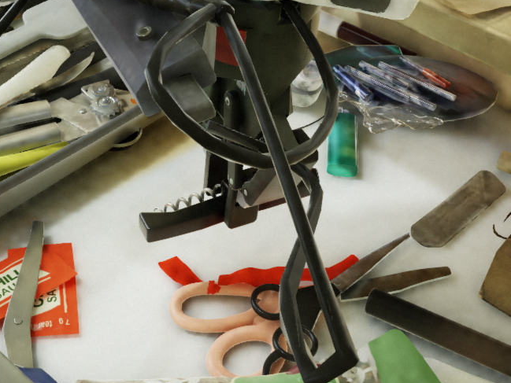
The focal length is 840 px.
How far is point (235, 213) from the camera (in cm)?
53.5
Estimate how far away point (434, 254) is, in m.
0.602
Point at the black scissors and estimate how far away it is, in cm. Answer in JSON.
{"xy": [364, 263], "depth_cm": 57.7}
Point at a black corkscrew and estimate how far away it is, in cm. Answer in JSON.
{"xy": [151, 232], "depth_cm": 52.9}
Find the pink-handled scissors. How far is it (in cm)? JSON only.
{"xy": [239, 328], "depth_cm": 52.9}
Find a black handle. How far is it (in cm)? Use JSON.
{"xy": [486, 357], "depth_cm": 51.8}
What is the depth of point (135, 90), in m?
0.368
